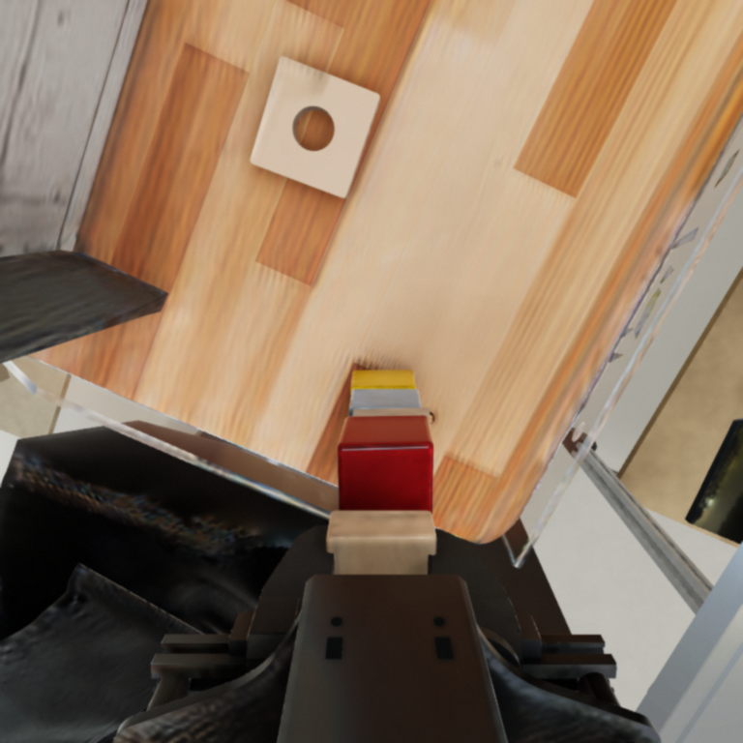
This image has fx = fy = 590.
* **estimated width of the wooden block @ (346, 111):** 4.4 centimetres
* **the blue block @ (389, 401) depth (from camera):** 23.9 centimetres
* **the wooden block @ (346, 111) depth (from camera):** 24.8 centimetres
